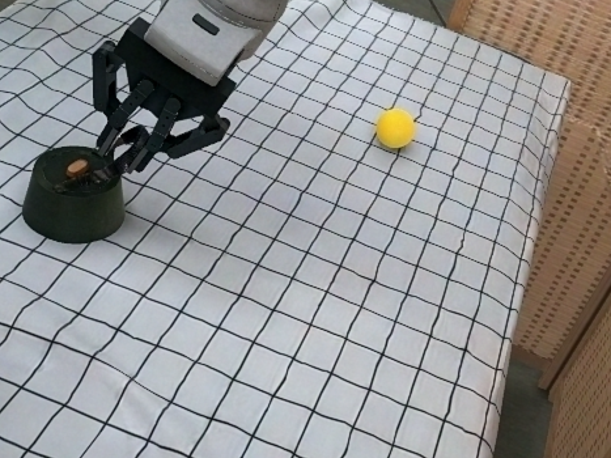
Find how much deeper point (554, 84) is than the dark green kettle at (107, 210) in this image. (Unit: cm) 47.8
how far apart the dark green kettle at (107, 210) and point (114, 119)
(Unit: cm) 11.4
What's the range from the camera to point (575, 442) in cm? 150.8
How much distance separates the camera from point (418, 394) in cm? 82.4
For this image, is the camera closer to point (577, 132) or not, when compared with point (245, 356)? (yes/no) No
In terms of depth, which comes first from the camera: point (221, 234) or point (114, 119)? point (114, 119)
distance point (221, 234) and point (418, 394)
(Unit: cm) 26.7
